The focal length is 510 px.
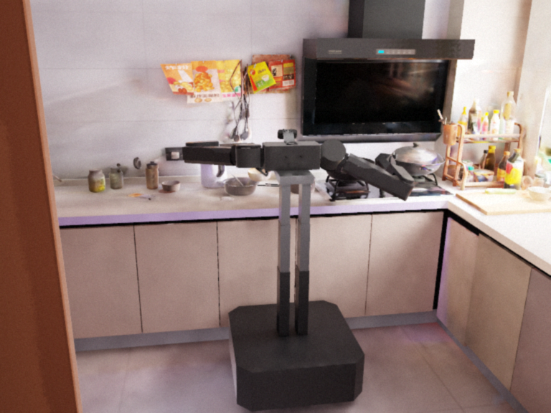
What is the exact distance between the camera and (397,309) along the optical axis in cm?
303.8

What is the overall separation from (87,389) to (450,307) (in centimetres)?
198.2

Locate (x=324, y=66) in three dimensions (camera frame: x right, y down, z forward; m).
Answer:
(0.288, -0.822, 3.014)

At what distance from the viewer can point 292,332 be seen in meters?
2.593

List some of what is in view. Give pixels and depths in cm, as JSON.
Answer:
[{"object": "cupboard", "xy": [391, 267], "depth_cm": 294.6}, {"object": "black range hood", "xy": [369, 38], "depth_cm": 282.6}, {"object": "wooden cutting board", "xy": [514, 203], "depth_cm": 273.7}, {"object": "wooden spice rack", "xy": [481, 184], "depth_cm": 304.7}]

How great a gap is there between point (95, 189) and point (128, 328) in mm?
800

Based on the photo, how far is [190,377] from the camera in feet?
8.689

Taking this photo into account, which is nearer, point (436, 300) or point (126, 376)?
point (126, 376)

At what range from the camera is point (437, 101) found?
3204mm

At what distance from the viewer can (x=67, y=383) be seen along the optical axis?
100.3cm

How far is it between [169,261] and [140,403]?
0.706 metres

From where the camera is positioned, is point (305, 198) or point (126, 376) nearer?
point (305, 198)

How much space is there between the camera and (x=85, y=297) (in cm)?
270.3

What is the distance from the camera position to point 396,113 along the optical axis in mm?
3183

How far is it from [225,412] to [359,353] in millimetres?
685

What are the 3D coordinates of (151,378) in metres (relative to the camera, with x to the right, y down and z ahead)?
(-0.639, 0.882, 2.640)

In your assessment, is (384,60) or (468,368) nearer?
(468,368)

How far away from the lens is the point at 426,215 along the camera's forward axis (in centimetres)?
287.9
